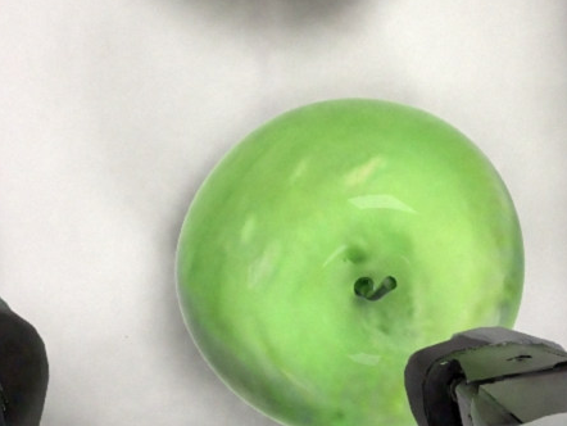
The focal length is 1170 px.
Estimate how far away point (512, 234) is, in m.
0.266
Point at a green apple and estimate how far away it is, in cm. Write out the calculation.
Location: (393, 193)
Endpoints: (228, 386), (469, 138)
Apparent size = sqrt((469 - 228)^2 + (386 - 138)^2) = 346 px
Actual size: about 8.0 cm
Distance = focal length * actual size / apparent size = 1170 * 8.0 / 346 = 27.1 cm
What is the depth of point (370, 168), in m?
0.257
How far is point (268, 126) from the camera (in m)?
0.278
